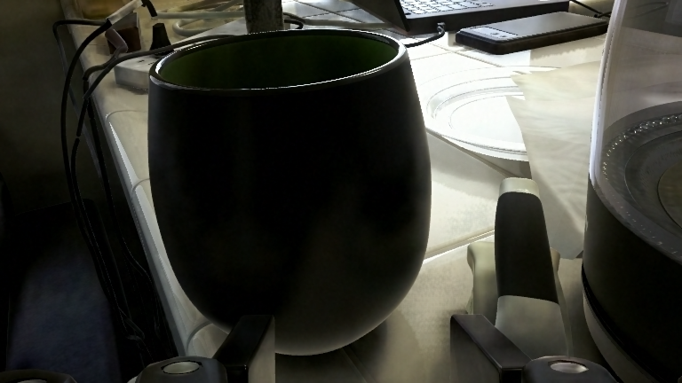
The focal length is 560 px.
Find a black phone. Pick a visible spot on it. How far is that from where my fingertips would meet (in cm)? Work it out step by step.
Where the fingertips would meet: at (361, 356), depth ≈ 12.1 cm
Black phone: at (565, 27), depth ≈ 61.8 cm
Ahead = object depth - fingertip depth = 61.8 - 12.1 = 49.7 cm
Right of the fingertips ≈ 24.5 cm
Down from the fingertips ≈ -21.9 cm
Straight-line distance = sqrt(ahead^2 + right^2 + down^2) = sqrt(49.7^2 + 24.5^2 + (-21.9)^2) = 59.6 cm
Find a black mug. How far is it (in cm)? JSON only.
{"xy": [261, 142], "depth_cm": 15.5}
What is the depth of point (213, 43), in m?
0.22
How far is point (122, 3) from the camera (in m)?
0.92
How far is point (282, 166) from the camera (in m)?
0.16
